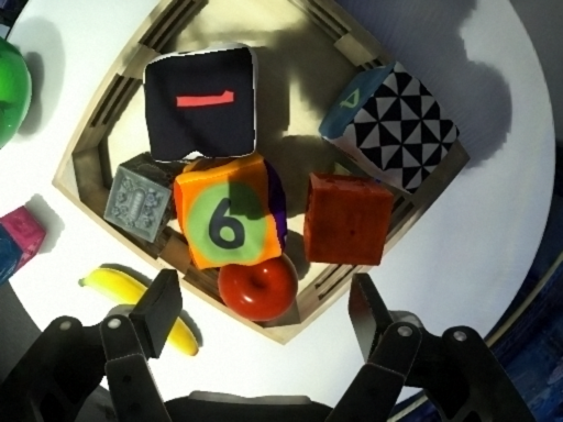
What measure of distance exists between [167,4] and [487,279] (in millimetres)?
533

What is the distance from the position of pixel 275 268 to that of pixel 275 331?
0.089 meters

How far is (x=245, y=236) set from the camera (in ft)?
0.679

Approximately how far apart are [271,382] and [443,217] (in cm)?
35.2

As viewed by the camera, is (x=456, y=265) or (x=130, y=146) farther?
(x=456, y=265)

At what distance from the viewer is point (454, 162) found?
9.07 inches

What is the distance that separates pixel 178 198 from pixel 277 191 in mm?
75

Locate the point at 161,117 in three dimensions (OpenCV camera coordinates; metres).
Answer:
(-0.080, -0.063, 0.169)

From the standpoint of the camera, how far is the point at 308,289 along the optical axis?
31.4 cm

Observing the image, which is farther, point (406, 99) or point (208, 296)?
point (208, 296)

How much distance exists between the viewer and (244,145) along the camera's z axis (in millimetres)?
186

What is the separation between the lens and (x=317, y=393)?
1.350ft

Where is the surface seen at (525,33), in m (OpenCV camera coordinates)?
(0.333, -0.243, 0.226)

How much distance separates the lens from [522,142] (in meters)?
0.281

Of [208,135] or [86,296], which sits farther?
[86,296]

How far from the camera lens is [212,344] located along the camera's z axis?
13.81 inches

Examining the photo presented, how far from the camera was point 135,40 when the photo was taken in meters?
0.174
